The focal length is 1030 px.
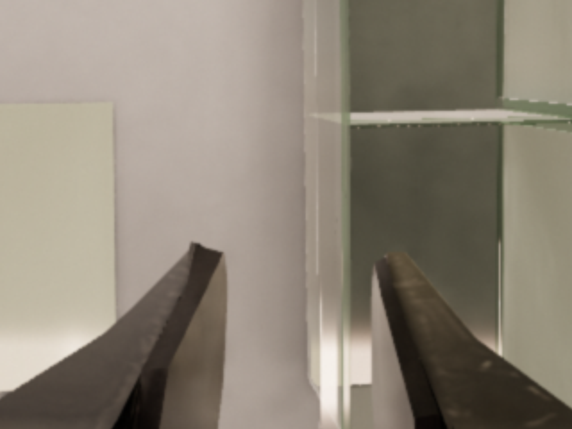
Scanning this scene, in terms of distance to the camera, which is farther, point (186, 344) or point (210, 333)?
point (210, 333)

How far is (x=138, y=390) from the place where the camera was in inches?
3.82

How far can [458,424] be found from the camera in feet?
0.28

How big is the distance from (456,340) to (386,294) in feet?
0.06

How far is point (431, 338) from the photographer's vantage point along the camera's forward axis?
108 mm

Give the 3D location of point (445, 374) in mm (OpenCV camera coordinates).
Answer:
(15, 15, 98)

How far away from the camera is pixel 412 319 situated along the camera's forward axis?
0.12 meters

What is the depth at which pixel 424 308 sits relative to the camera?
119 millimetres

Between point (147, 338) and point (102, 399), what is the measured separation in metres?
0.02

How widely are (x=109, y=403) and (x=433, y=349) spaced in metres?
0.03

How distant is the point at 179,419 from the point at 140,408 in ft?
0.04

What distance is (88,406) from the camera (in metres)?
0.09

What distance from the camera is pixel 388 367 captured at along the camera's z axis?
0.383ft

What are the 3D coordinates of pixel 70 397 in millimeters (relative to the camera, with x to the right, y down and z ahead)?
(-19, 16, 93)

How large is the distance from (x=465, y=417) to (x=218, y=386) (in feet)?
0.20

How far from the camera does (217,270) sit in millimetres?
137

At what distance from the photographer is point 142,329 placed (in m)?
0.11

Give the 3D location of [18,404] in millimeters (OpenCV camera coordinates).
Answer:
(-23, 17, 91)
